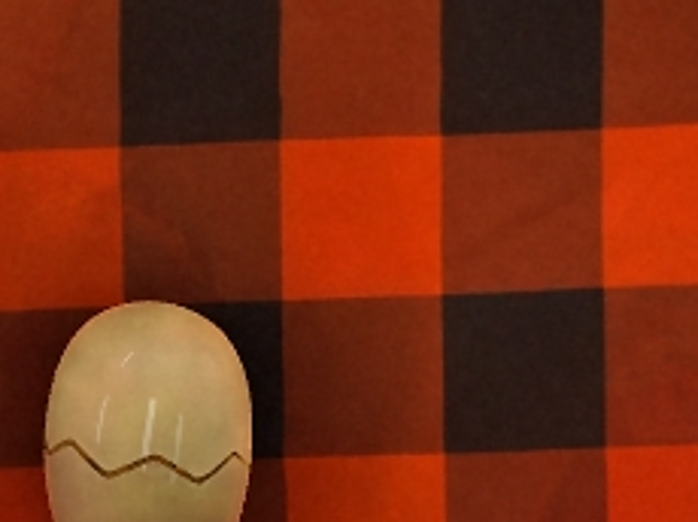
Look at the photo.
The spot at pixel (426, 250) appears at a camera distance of 17 centimetres.
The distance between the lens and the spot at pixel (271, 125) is 16 centimetres.
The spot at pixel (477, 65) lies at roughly 18 centimetres from the camera.
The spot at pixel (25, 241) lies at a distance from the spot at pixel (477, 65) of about 12 centimetres.
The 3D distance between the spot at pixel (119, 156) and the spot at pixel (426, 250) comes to 8 centimetres.
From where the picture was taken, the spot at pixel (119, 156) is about 15 centimetres away.
